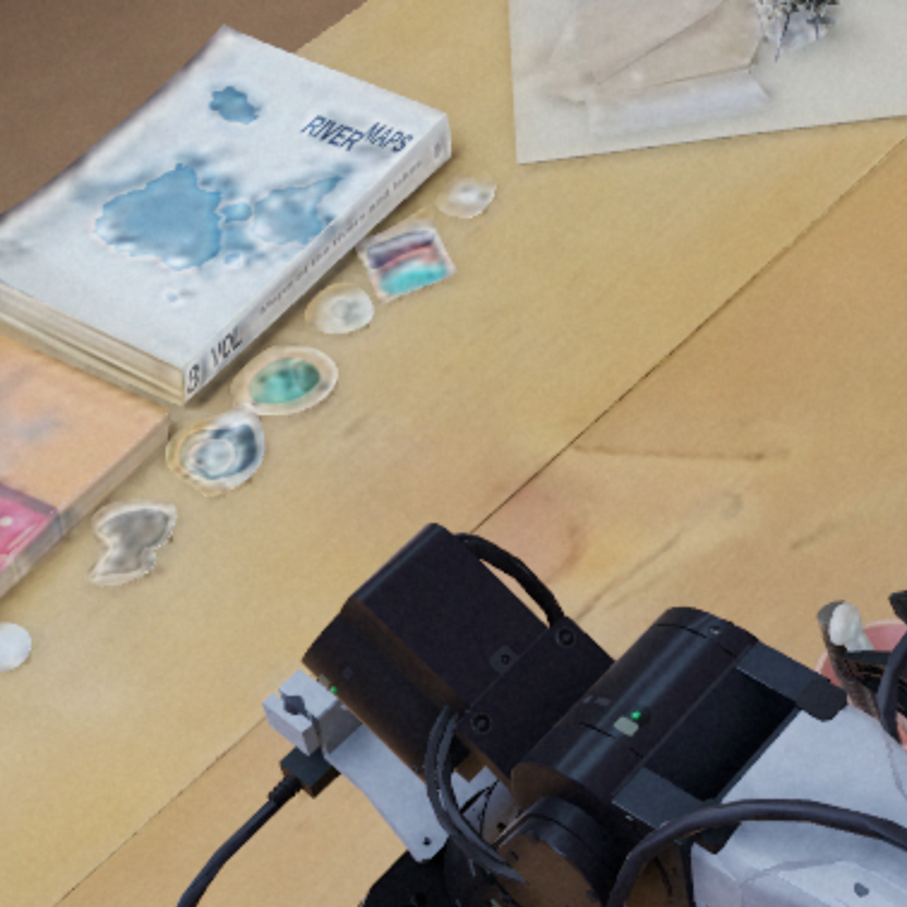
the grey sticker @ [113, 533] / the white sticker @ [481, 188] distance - 36 cm.
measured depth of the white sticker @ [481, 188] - 143 cm.
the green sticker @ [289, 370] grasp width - 7 cm.
